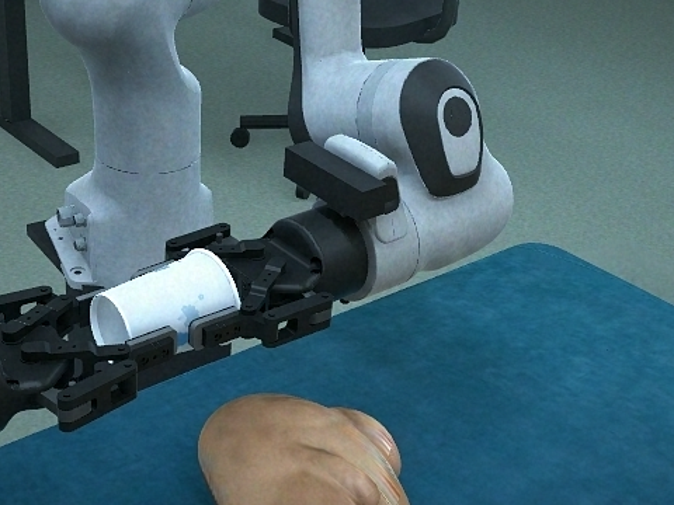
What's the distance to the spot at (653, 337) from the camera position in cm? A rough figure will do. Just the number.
125
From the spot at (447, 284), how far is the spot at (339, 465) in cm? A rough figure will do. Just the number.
49
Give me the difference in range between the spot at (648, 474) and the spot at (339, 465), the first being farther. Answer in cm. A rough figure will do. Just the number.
18
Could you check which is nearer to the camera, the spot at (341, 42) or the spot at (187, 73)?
spot at (341, 42)
